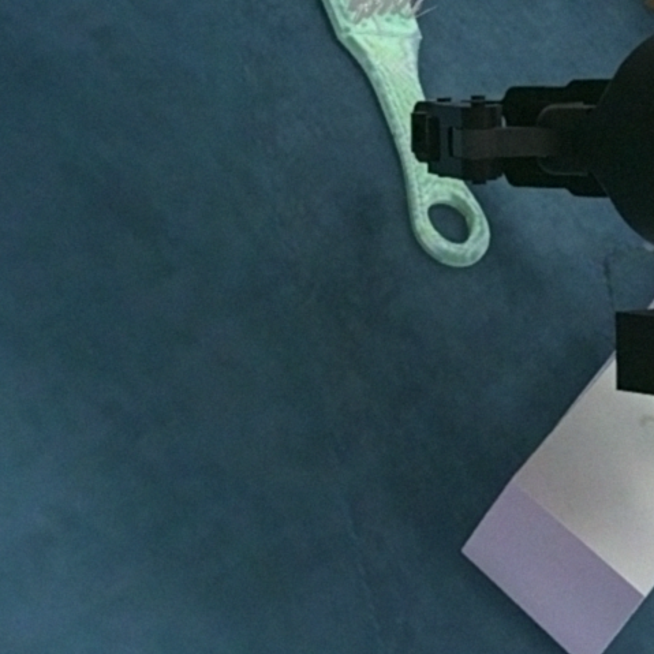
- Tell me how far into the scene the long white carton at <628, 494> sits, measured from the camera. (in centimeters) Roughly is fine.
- 119 cm or so.
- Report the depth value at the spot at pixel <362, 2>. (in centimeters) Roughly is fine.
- That's 131 cm.
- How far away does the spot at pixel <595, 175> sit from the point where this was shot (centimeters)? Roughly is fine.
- Roughly 114 cm from the viewpoint.
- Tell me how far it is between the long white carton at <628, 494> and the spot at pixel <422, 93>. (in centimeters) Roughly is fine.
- roughly 20 cm
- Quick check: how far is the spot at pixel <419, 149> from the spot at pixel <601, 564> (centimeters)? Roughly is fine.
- It's about 17 cm.
